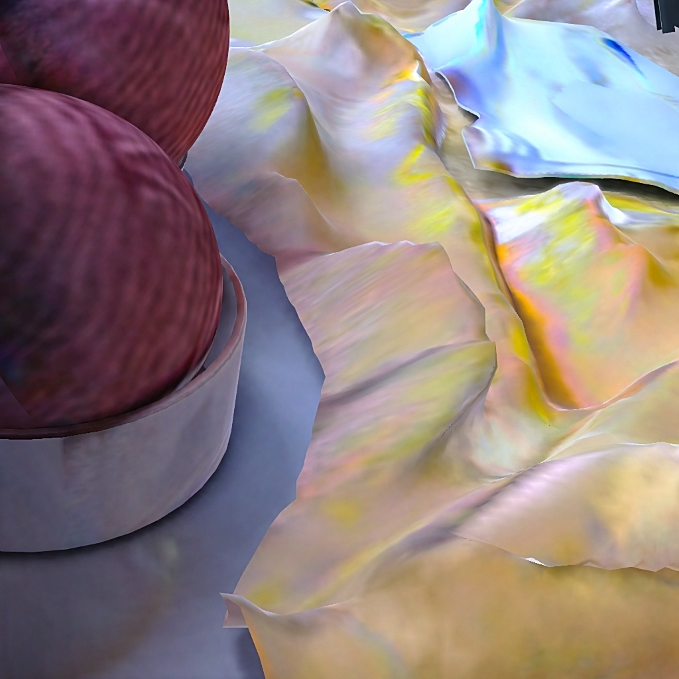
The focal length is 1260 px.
depth of the spot at column 407, row 138 relative to the spot at column 49, row 267, how much more
(in centimetres)
=> 15.3
The spot at column 50, row 203 or the spot at column 608, row 270: which one is nearer the camera?
=> spot at column 50, row 203
What distance is the spot at column 309, row 475 from the camera at (centimetres)?
=> 23.6
Give the 3D distance separating the spot at column 608, row 270 and the spot at column 407, row 138. (in centimetres)
=> 7.9
Please estimate how far the spot at column 313, row 464 lies from the spot at column 309, row 475. (in centimetres)
=> 0.2
